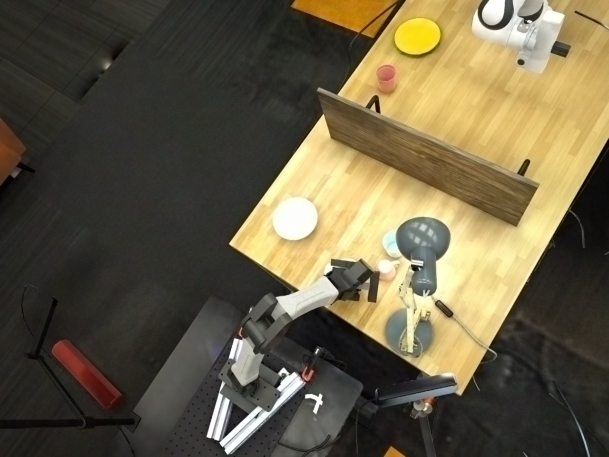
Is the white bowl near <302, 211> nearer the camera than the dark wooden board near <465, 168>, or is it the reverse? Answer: the dark wooden board
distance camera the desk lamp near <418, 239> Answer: 1.15 m
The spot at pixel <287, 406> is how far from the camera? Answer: 1.49 m
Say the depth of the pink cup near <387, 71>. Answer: 1.79 m
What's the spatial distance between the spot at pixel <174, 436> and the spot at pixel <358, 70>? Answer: 1.45 m
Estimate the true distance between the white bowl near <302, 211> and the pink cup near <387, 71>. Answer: 0.61 m
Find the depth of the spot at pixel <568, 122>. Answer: 1.63 m
